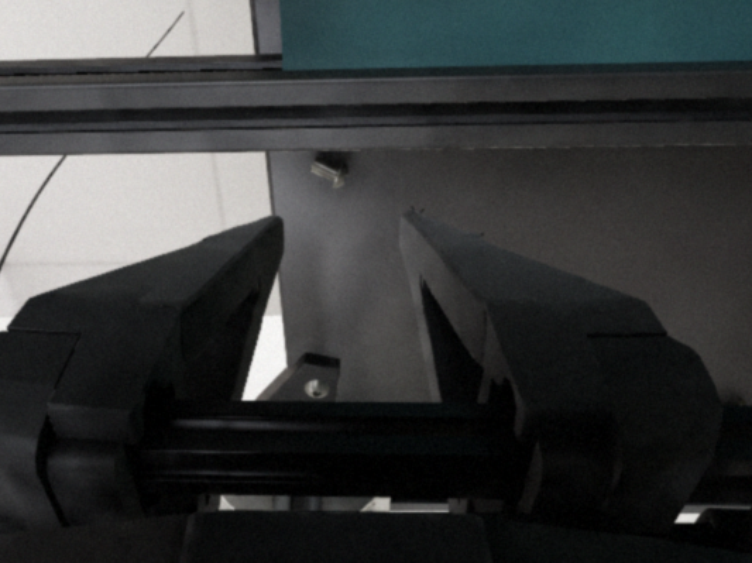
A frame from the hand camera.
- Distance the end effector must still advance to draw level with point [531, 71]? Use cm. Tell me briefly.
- 1.8 centimetres forward.
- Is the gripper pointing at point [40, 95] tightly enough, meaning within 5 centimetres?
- no
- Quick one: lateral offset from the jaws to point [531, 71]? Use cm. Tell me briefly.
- Should be 4.6 centimetres to the right.
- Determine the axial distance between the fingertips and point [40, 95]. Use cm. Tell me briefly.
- 1.7 centimetres along the approach axis.
